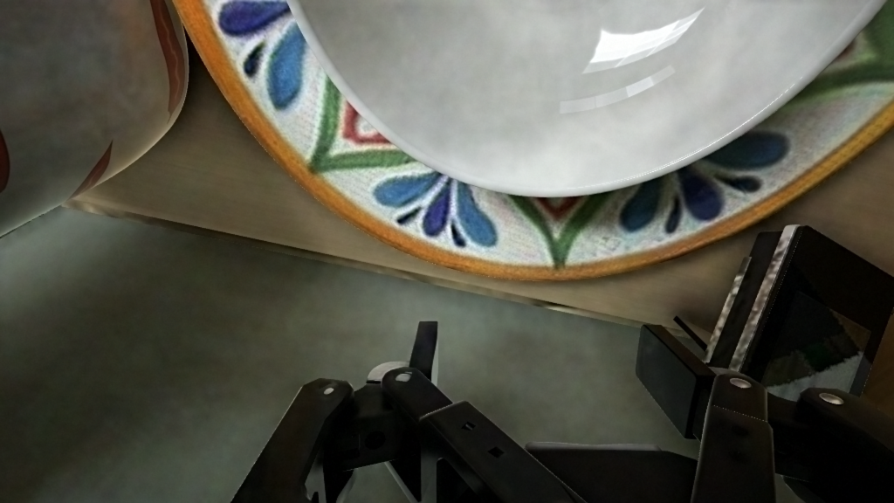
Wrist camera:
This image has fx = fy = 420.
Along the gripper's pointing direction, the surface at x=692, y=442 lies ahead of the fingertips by 1.1 centimetres.
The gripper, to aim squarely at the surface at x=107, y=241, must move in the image up.
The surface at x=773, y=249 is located 11.3 centimetres from the end effector's fingertips.
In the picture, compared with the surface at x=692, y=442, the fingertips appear higher.
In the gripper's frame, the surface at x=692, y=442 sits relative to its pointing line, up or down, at 5.8 centimetres down.
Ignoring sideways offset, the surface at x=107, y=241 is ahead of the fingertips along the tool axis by 6.5 centimetres.
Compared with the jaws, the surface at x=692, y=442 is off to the right.
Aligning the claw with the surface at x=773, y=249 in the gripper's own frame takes 10.7 centimetres right and 3.0 centimetres up.
